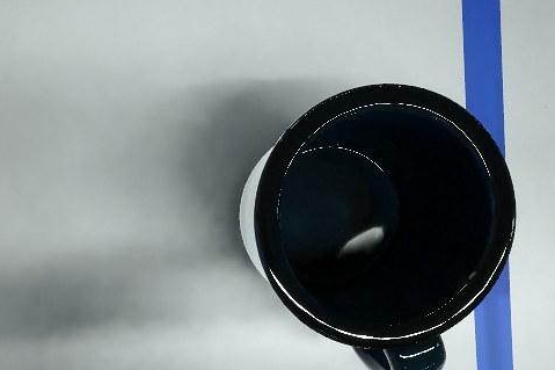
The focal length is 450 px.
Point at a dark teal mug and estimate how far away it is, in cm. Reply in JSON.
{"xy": [377, 247], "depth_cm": 25.4}
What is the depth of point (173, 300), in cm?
26.3
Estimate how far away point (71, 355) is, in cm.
26.0
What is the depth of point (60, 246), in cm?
25.6
